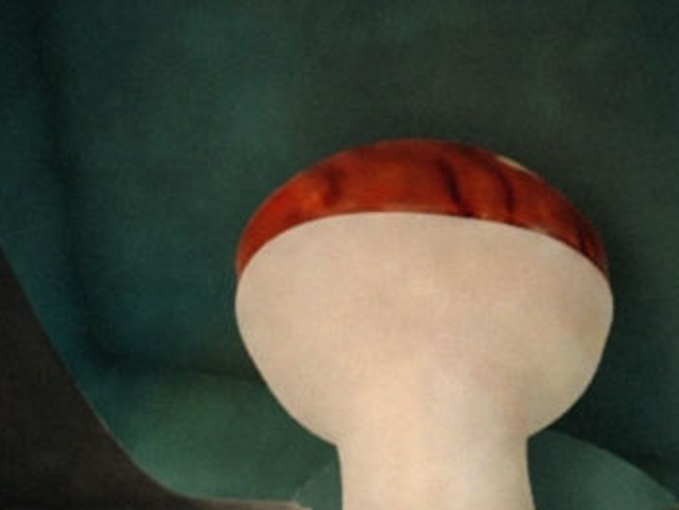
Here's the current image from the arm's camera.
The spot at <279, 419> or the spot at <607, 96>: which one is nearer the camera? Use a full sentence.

Depth-wise, of the spot at <279, 419> and the spot at <607, 96>, the nearer is the spot at <607, 96>.

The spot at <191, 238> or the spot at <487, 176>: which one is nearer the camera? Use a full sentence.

Depth-wise, of the spot at <191, 238> and the spot at <487, 176>, the nearer is the spot at <487, 176>.

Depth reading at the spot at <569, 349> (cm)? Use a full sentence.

The camera sees the spot at <569, 349> at a depth of 13.6 centimeters.

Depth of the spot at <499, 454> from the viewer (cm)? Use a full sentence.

From where the picture was taken, the spot at <499, 454> is about 12.8 centimeters away.

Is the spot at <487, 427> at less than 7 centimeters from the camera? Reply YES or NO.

NO

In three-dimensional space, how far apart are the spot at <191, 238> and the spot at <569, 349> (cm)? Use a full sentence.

A string stretched from the spot at <191, 238> to the spot at <569, 349> would measure 7.0 centimeters.

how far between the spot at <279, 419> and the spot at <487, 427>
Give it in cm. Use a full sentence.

The spot at <487, 427> lies at a distance from the spot at <279, 419> of about 6.4 centimeters.

